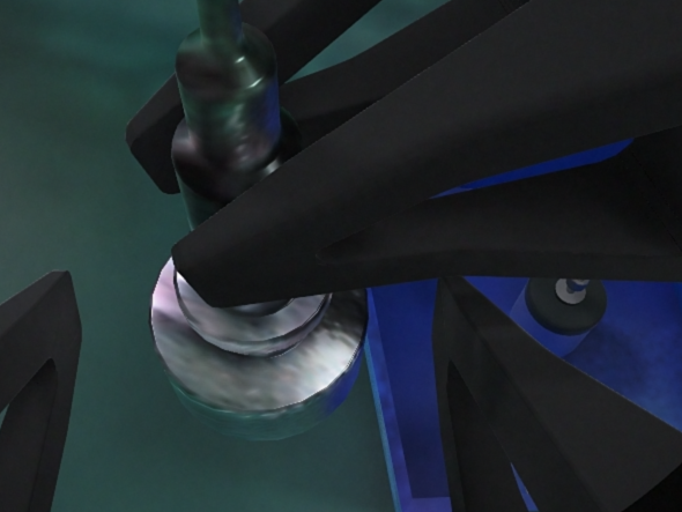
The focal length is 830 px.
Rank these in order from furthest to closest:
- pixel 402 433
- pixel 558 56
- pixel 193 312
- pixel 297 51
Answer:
pixel 402 433 → pixel 193 312 → pixel 297 51 → pixel 558 56

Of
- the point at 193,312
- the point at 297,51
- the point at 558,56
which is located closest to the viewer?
the point at 558,56

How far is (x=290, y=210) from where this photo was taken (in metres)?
0.09

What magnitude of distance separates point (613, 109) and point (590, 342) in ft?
0.59

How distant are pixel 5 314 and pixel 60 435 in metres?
0.03

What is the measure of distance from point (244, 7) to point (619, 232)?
55 millimetres

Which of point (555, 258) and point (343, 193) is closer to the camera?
point (343, 193)

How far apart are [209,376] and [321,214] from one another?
5.3 cm

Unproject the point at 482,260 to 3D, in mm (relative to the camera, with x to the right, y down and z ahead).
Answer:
(18, 1, 107)

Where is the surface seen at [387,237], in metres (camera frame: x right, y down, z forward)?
(0.006, -0.002, 0.102)

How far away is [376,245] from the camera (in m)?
0.10

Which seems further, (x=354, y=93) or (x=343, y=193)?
(x=354, y=93)

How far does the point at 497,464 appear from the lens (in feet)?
0.40

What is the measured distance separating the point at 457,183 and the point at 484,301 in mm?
37

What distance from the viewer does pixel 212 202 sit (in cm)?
9.1

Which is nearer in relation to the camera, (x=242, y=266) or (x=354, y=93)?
(x=242, y=266)

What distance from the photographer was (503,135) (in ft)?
0.26

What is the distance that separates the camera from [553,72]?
0.244 feet

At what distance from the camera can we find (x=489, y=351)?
0.10 metres

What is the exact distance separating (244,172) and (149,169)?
0.02 metres

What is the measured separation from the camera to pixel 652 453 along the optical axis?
0.259 feet

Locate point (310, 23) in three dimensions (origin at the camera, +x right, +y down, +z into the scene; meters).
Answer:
(-0.003, -0.026, 0.093)

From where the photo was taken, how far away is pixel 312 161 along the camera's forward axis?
85 mm
